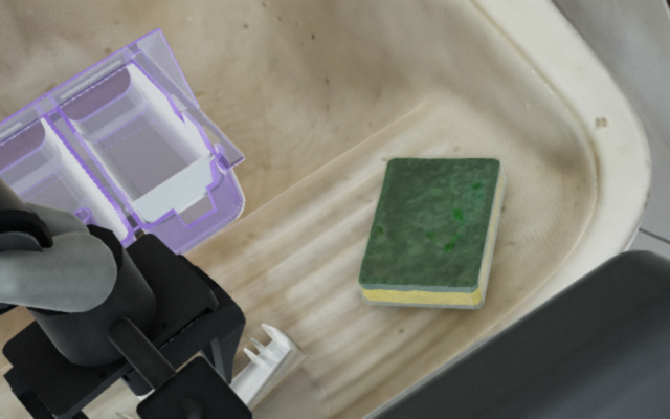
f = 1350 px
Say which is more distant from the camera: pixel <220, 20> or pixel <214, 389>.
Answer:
Probably pixel <220, 20>.
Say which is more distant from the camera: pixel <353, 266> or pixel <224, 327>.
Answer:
Probably pixel <353, 266>.
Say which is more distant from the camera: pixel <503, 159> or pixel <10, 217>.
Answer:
Probably pixel <503, 159>.
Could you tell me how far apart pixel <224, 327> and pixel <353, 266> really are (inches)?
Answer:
Approximately 6.5 inches.
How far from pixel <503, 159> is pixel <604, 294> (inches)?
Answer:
approx 22.8 inches
